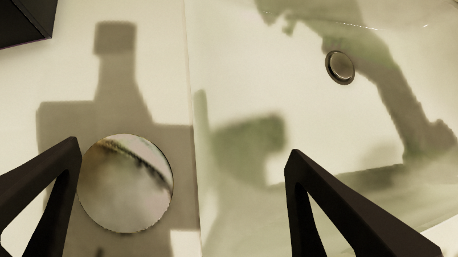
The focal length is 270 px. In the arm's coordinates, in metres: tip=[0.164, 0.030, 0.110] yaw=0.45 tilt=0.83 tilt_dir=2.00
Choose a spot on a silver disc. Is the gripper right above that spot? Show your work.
Silver disc: pixel (136, 192)
Going straight down, the gripper lands at: (181, 160)
Offset right in the picture ≈ -0.030 m
Offset up in the picture ≈ -0.025 m
Picture right, in the arm's axes = (cos(yaw), sin(yaw)) = (cos(0.45), sin(0.45)) = (0.900, 0.435)
Picture up, in the arm's axes = (-sin(yaw), cos(yaw)) = (-0.435, 0.900)
Move = offset right · picture right + offset up · picture up = -0.030 · (0.900, 0.435) + (-0.025) · (-0.435, 0.900) = (-0.016, -0.036) m
Goal = tip + move = (0.164, 0.030) + (-0.016, -0.036) = (0.148, -0.006) m
Length of the move = √((-0.016)² + (-0.036)²) = 0.039 m
Lined up (within 0.02 m)? 0.039 ≥ 0.02, so no
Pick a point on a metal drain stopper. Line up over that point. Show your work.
Metal drain stopper: pixel (340, 61)
Going straight down, the gripper lands at: (181, 160)
Offset right in the picture ≈ 0.253 m
Offset up in the picture ≈ 0.180 m
Picture right, in the arm's axes = (cos(yaw), sin(yaw)) = (cos(0.45), sin(0.45)) = (0.900, 0.435)
Picture up, in the arm's axes = (-sin(yaw), cos(yaw)) = (-0.435, 0.900)
Move = offset right · picture right + offset up · picture up = 0.253 · (0.900, 0.435) + 0.180 · (-0.435, 0.900) = (0.149, 0.272) m
Goal = tip + move = (0.164, 0.030) + (0.149, 0.272) = (0.313, 0.302) m
Length of the move = √(0.149² + 0.272²) = 0.310 m
Lined up to begin with (within 0.02 m)? 0.310 ≥ 0.02, so no
